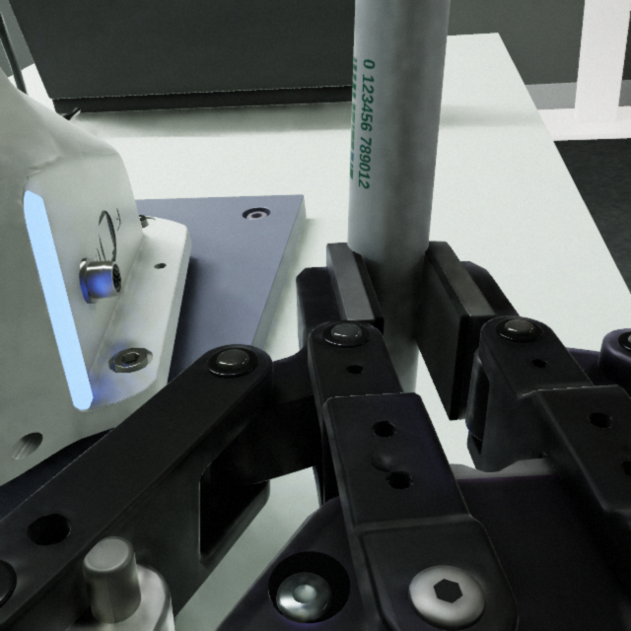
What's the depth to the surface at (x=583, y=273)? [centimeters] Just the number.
37.2
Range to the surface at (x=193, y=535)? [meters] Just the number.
0.097
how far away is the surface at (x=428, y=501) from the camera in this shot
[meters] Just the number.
0.074
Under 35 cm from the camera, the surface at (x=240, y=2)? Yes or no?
No.
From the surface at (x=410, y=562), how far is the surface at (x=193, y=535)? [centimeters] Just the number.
4.2
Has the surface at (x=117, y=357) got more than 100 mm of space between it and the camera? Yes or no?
Yes.
